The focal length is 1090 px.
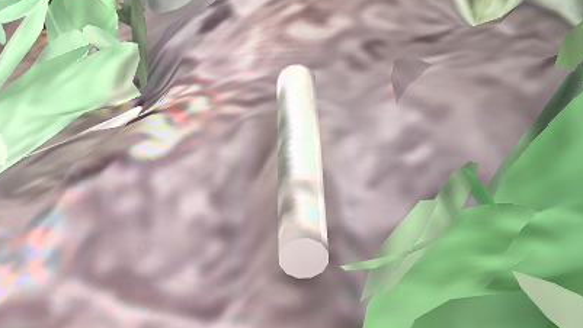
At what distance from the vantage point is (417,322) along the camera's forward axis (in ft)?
0.84

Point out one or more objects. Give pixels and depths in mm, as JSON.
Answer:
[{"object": "pale cylinder", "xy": [294, 176], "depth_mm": 310}]

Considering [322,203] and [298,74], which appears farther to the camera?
[298,74]

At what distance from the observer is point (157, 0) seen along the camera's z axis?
1.582ft

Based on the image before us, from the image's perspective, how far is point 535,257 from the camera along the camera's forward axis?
279 millimetres

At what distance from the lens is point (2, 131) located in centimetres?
41.7

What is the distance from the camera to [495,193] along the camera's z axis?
1.050 ft

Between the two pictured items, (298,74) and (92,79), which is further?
(92,79)

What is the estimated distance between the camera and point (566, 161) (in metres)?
0.31

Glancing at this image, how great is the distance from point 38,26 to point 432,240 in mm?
236

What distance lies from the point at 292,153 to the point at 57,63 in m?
0.16

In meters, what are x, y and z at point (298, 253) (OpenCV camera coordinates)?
(0.002, 0.024, 0.287)

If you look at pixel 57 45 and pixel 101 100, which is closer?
pixel 101 100

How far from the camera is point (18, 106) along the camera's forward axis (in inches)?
16.87

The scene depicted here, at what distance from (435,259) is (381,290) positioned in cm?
1.8

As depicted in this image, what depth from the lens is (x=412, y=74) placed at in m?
0.38

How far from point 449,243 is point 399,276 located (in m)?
0.02

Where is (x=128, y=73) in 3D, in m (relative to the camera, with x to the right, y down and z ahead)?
(-0.063, -0.035, 0.417)
